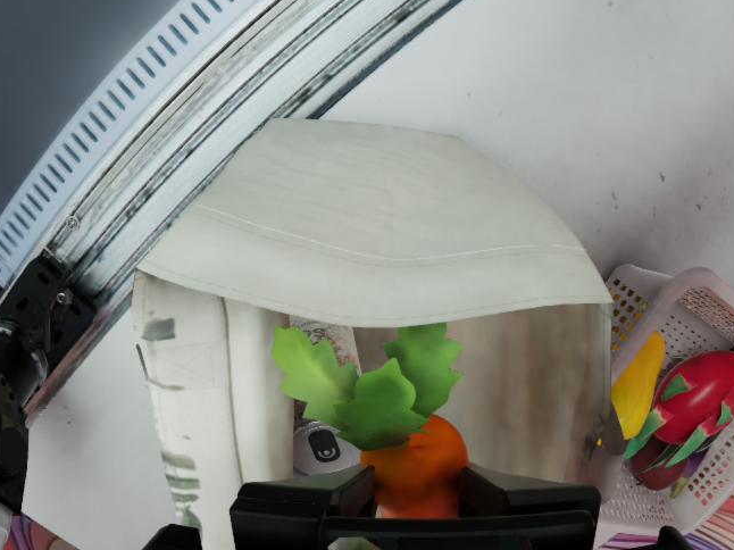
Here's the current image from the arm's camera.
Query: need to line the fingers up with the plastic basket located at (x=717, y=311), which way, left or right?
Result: right
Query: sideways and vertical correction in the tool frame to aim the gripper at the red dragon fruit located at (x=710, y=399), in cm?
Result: 28.7 right, then 7.4 down
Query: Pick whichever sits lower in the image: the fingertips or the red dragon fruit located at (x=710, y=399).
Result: the fingertips
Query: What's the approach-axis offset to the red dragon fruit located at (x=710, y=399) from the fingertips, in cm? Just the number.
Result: 26.0
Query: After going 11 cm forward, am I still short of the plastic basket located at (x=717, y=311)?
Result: yes
